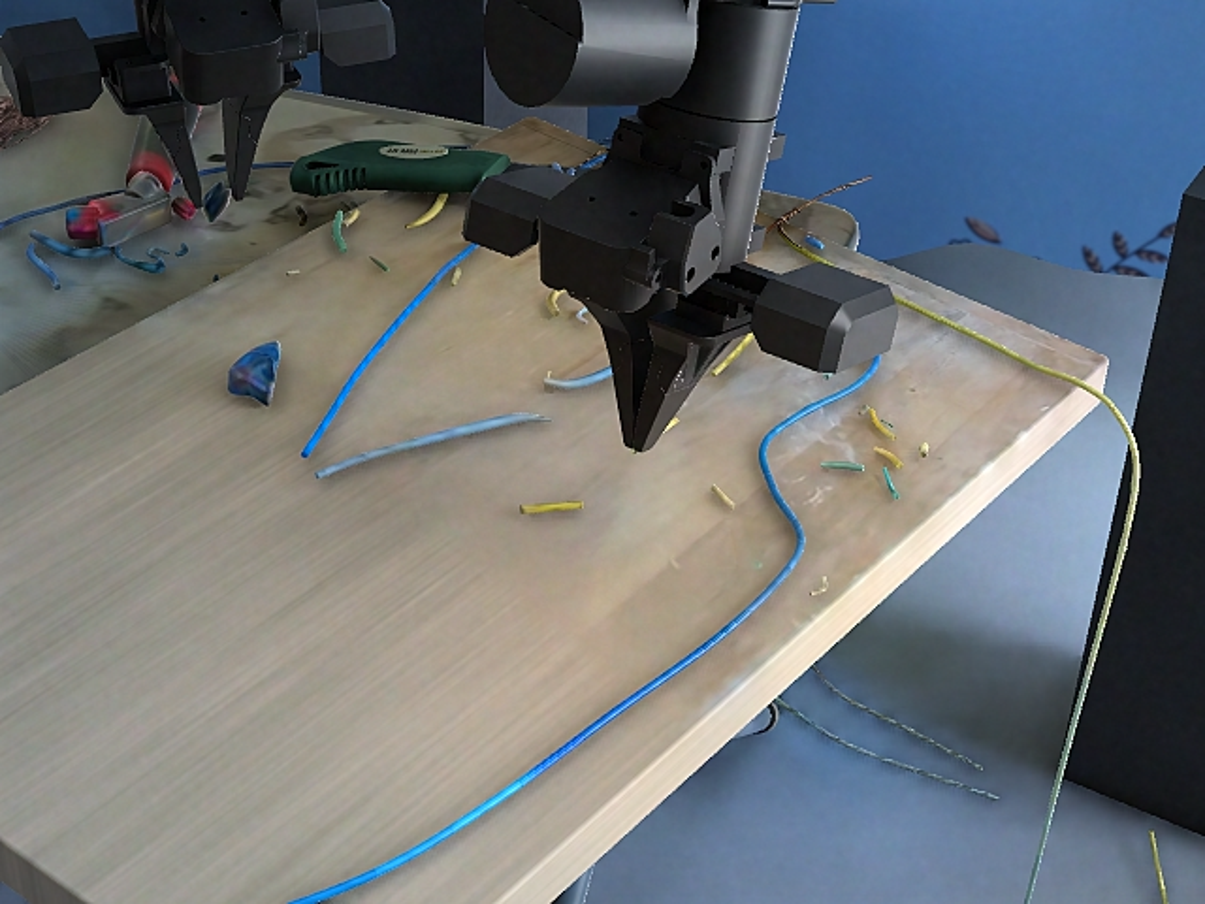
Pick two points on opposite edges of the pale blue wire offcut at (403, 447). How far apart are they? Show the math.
True size ≈ 10.7 cm
Edges: (325, 467), (538, 415)
Size in pixels = √((538 - 325)² + (467 - 415)²) = 219 px
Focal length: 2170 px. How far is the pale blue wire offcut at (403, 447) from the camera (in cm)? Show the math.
Distance = focal length × true size / size in pixels = 2170 × 10.7 / 219 = 106.0 cm
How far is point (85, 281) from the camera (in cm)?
118.5
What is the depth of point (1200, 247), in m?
1.258
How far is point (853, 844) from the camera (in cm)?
147.2
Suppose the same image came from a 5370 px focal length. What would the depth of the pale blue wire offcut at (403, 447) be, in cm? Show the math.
Distance = focal length × true size / size in pixels = 5370 × 10.7 / 219 = 262.4 cm
